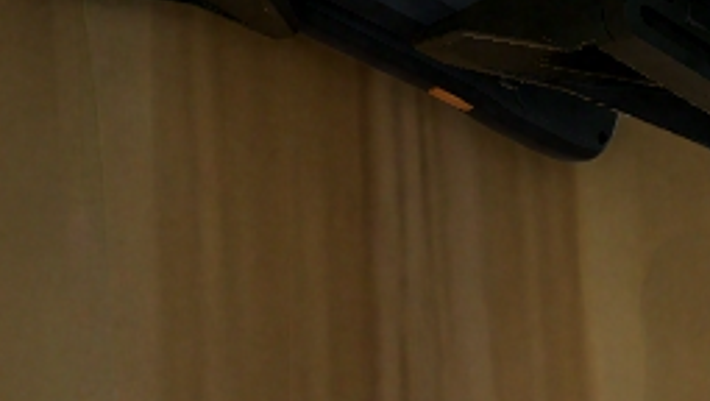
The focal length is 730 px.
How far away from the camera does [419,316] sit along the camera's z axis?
234 mm

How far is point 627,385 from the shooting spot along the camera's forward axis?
0.860 ft

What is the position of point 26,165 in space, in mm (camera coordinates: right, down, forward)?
(-86, -9, 195)

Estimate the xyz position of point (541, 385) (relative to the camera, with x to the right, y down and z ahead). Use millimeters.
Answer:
(64, 63, 249)

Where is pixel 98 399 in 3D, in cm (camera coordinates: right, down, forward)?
(-6.8, 5.3, 19.8)

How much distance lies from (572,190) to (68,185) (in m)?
0.166

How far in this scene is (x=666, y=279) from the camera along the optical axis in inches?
10.69

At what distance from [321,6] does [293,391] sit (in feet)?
0.367

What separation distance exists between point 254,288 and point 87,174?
0.185 feet

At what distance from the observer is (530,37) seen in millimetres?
145

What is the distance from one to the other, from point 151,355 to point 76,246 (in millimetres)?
36

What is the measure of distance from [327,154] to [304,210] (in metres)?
0.019

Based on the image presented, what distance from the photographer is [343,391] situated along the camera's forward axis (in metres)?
0.223

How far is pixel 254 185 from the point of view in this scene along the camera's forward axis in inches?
8.54

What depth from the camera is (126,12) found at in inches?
8.13

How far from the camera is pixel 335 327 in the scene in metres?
0.223

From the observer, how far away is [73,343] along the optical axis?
19.7 cm

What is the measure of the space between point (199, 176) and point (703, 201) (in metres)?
0.193
